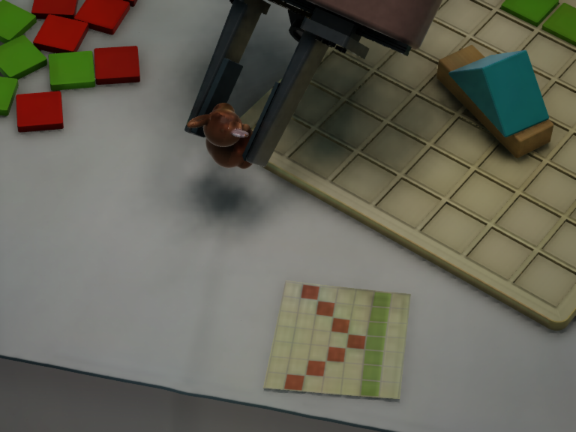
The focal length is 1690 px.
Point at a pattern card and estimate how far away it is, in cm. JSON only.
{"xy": [310, 340], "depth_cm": 85.9}
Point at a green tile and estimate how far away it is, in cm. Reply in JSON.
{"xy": [73, 63], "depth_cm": 97.7}
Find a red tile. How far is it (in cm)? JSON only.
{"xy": [70, 37], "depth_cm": 99.1}
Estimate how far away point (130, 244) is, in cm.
89.9
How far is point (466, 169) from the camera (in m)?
0.930
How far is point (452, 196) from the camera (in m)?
0.917
